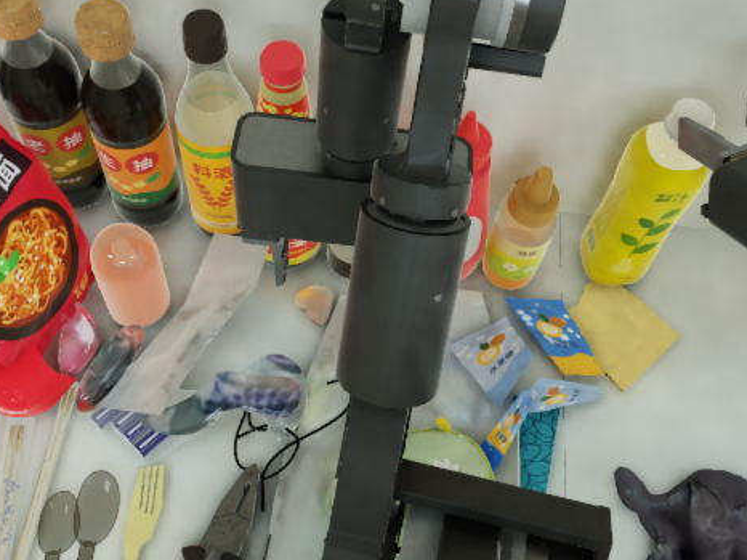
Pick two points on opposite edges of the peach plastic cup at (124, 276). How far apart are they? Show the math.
Actual size ≈ 4.9 cm
Edge pixels: (99, 285), (161, 264)
Apparent size = √((161 − 99)² + (285 − 264)²) = 65 px
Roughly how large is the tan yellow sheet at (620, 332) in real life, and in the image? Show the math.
Actual size ≈ 8.2 cm
Edge pixels: (582, 294), (651, 364)
Apparent size = √((651 − 582)² + (364 − 294)²) = 98 px
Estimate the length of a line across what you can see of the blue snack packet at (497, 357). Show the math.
Actual size ≈ 5.1 cm
Edge pixels: (477, 332), (516, 380)
Apparent size = √((516 − 477)² + (380 − 332)²) = 62 px
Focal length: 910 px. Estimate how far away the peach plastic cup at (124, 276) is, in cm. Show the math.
Distance from the camera = focal length × actual size / apparent size = 910 × 4.9 / 65 = 68.6 cm
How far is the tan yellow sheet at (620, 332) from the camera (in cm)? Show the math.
Distance from the camera = focal length × actual size / apparent size = 910 × 8.2 / 98 = 76.1 cm
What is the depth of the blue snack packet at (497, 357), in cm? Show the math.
Distance from the camera = focal length × actual size / apparent size = 910 × 5.1 / 62 = 74.9 cm
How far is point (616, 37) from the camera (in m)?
0.654
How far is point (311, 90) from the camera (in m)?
0.733
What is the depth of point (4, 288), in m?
0.661
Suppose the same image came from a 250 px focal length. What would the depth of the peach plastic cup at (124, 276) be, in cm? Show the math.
Distance from the camera = focal length × actual size / apparent size = 250 × 4.9 / 65 = 18.8 cm
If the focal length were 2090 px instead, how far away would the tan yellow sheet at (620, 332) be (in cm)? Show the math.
Distance from the camera = focal length × actual size / apparent size = 2090 × 8.2 / 98 = 174.9 cm
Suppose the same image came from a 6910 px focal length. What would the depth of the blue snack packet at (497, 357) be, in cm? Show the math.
Distance from the camera = focal length × actual size / apparent size = 6910 × 5.1 / 62 = 568.4 cm
